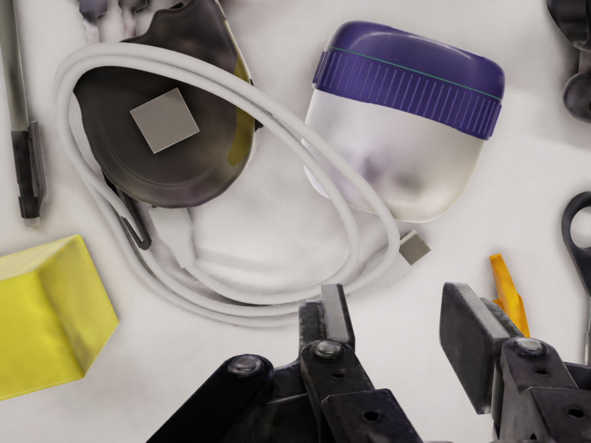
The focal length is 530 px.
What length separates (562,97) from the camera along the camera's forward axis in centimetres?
22.6

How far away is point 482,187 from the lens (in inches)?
9.65

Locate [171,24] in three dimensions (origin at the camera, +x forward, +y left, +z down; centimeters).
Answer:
(19.2, 4.5, -7.2)

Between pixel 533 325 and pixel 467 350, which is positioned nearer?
pixel 467 350

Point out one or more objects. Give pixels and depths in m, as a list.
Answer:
- coiled white cable (390,261): 0.220 m

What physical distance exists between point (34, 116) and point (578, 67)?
240 millimetres

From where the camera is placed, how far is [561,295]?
0.262 meters

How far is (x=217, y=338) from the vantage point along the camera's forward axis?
267 millimetres

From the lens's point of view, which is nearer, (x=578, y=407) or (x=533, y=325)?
(x=578, y=407)

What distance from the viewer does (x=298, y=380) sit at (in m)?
0.117

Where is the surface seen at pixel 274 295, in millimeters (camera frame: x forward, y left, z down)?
(247, 10, 35)

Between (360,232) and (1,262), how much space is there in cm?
16.5

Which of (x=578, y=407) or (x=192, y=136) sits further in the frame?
(x=192, y=136)

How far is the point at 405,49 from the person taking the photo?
18.6 cm

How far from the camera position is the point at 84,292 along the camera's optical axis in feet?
0.775

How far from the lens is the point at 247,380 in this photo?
0.109 metres

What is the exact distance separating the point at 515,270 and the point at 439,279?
0.123 ft

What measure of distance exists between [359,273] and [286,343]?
0.172 ft
